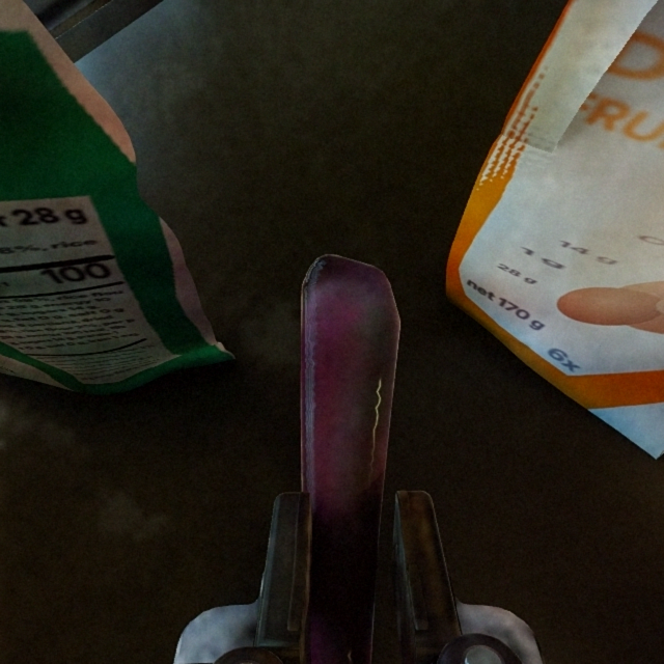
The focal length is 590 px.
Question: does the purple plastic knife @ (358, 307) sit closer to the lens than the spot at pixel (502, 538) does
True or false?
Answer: true

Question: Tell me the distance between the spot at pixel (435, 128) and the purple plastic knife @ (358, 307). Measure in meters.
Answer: 0.175

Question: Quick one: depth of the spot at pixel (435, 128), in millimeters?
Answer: 281

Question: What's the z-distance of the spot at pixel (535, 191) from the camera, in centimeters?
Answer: 15.9

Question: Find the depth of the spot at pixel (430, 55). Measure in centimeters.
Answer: 29.4

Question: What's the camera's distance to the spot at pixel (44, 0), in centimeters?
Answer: 69.2

